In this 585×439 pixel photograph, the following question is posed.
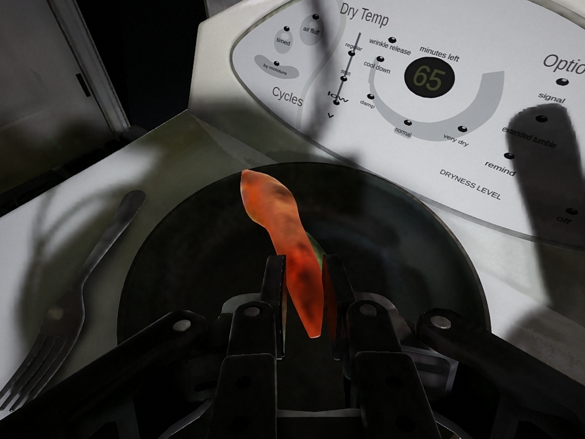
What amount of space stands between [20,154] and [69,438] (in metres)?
1.559

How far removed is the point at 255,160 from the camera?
31.7cm

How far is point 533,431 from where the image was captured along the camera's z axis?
0.258 ft

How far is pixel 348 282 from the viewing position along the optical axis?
0.113 m

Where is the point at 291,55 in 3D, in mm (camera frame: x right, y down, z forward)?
(-1, -136, 280)

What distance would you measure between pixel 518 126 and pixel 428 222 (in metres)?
0.078

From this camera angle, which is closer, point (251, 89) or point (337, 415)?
point (337, 415)

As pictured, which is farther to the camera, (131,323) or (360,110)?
(360,110)

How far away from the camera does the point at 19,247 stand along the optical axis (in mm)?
253

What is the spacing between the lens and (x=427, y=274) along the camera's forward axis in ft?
0.742

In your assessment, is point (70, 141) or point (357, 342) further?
point (70, 141)

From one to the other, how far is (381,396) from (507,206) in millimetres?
208

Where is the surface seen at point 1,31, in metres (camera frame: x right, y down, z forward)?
(-0.889, -0.575, 1.034)

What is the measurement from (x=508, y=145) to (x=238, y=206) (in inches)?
7.37

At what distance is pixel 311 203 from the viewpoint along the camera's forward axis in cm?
26.8

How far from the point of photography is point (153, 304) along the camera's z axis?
0.678 ft

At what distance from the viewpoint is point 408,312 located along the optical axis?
0.219m
